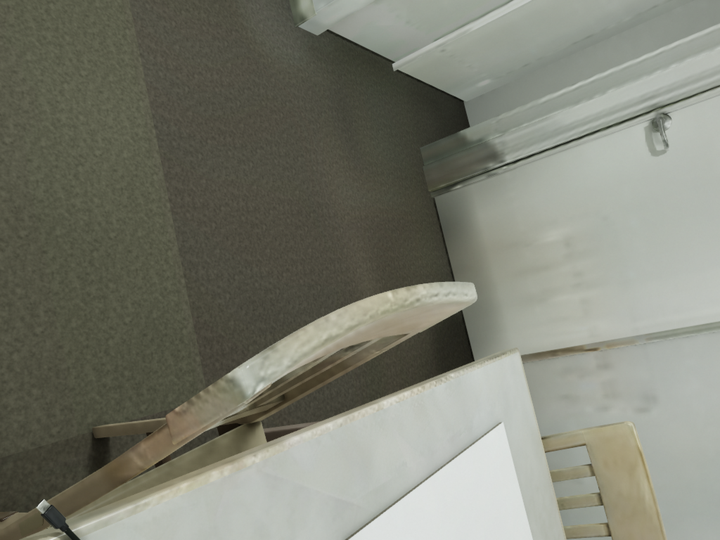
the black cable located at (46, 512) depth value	39.7 cm
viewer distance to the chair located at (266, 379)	42.5 cm
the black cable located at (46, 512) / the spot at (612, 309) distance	232.0 cm
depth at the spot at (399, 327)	71.2 cm
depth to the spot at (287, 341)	45.2 cm
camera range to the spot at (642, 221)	229.6 cm
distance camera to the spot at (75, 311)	125.2 cm
